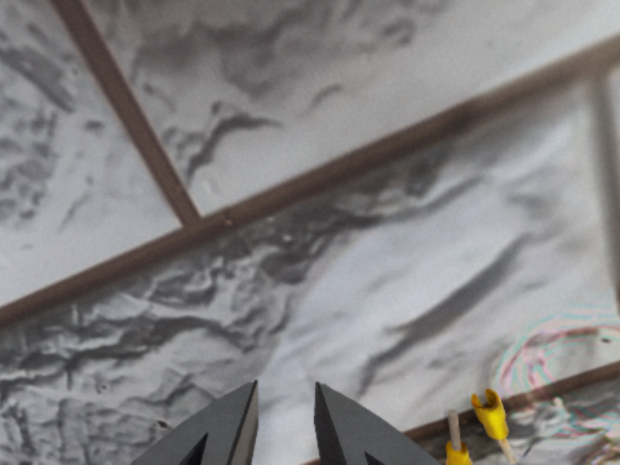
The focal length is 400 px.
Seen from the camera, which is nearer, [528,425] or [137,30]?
[137,30]

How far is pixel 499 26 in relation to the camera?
0.090 m

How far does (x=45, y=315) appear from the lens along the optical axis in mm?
106

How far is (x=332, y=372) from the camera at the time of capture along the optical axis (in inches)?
4.77

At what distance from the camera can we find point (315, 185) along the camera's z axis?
0.099 metres

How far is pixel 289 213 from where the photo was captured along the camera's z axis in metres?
0.101

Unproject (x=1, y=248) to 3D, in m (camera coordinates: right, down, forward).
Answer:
(-0.079, 0.004, 0.098)

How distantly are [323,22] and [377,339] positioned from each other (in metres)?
0.083

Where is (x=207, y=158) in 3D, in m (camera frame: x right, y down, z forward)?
(-0.025, -0.018, 0.094)

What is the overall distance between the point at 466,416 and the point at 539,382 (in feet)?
0.078

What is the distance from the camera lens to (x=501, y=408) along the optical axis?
0.124 meters

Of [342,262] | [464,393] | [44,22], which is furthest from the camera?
[464,393]

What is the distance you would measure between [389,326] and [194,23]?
91mm

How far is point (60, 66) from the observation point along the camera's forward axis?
8.4 centimetres

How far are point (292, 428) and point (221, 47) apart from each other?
111 mm

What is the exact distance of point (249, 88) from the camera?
89 millimetres

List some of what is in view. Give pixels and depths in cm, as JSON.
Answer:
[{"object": "yellow ferrule", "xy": [495, 420], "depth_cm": 12.4}]

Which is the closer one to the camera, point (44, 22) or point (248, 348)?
point (44, 22)
